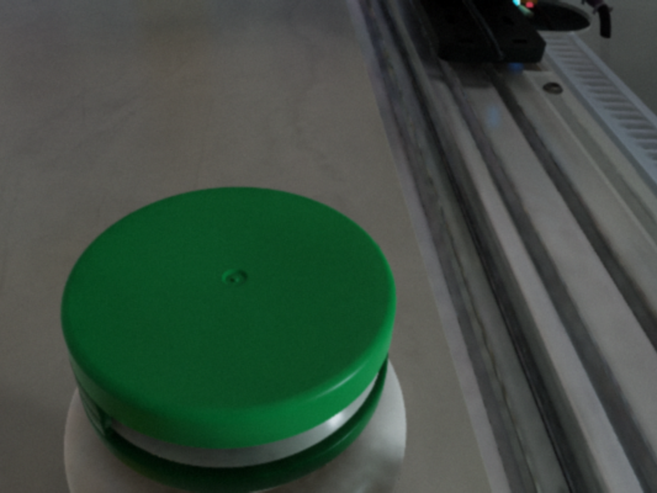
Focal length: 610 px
The point at (519, 334) is further than the point at (91, 313) by how much? Answer in a sentence. -> The offset in depth of the point at (519, 334) relative to the point at (91, 313) is 7 in.
What's the distance between the point at (41, 378) and the point at (534, 258)? Answer in a sentence. -> The 3D distance between the point at (41, 378) and the point at (534, 258) comes to 8 in.
Find out if the point at (496, 353) is farther than 5 in from the camera
Answer yes or no. -> yes
How far apart are the point at (496, 353) and the point at (91, 313) in real space, point to point? Answer in a sentence. -> The vector from the point at (496, 353) to the point at (91, 313) has a length of 8 in.
Tell me how far into the scene the point at (436, 240) sits, measured from the camera. Answer in a sentence. -> The point at (436, 240) is at a depth of 12 in.
From the camera, how far is the point at (534, 258)? Answer in a sentence. -> In this image, the depth of the point at (534, 258) is roughly 10 in.
Calculate the distance from the point at (436, 240) to the point at (519, 334). Answer in a sentence. -> The Euclidean distance from the point at (436, 240) to the point at (519, 334) measures 3 in.
